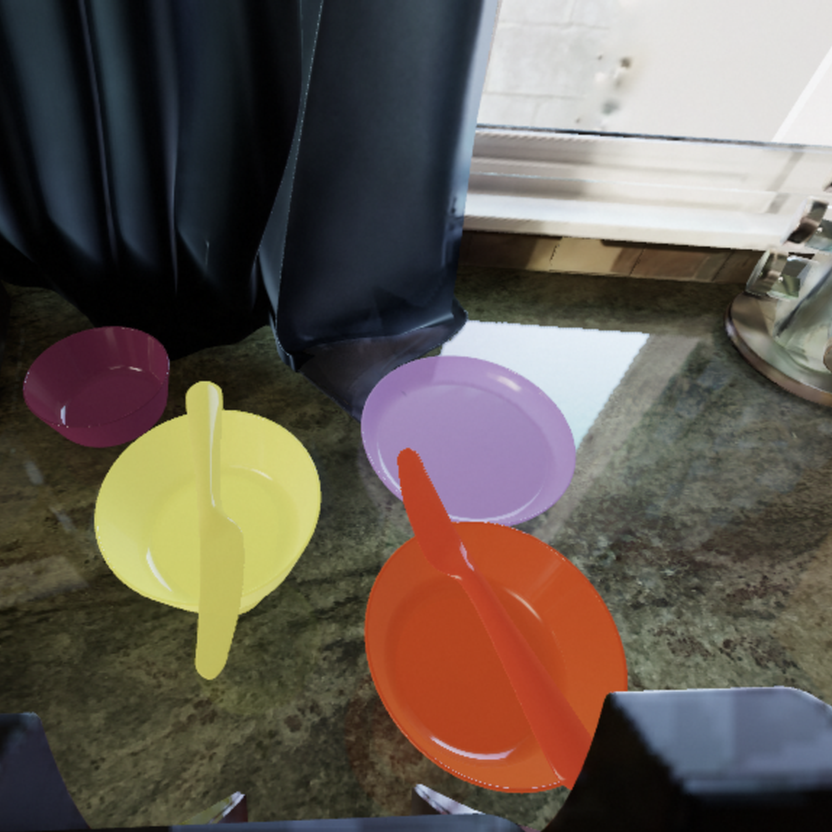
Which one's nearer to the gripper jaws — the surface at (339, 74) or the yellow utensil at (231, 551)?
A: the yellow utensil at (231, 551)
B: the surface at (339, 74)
A
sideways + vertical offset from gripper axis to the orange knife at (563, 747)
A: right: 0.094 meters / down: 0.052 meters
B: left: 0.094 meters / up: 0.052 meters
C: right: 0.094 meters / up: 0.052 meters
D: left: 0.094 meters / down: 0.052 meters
A
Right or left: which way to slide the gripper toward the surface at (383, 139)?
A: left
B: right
B
